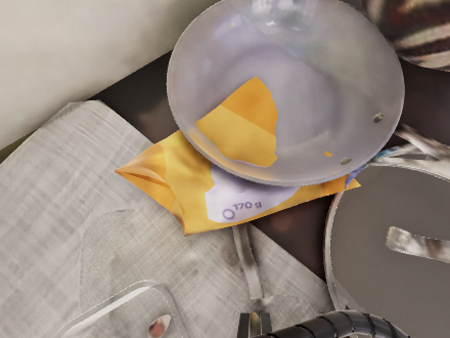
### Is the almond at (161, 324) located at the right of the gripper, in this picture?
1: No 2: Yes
1

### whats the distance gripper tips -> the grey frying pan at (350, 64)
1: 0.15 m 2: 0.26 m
2

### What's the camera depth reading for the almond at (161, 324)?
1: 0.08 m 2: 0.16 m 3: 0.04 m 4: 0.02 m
2

